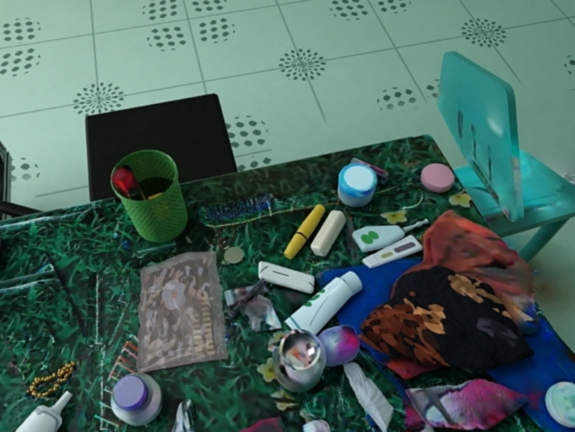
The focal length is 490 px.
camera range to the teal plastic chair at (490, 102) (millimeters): 743
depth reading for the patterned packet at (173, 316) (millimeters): 625
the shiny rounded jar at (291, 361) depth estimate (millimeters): 537
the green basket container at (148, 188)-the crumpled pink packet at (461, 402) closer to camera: crumpled pink packet
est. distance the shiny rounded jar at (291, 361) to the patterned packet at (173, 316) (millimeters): 176
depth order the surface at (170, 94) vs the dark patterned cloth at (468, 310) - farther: surface at (170, 94)
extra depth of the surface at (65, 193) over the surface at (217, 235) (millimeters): 940
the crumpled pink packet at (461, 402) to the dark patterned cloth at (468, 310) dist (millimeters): 107
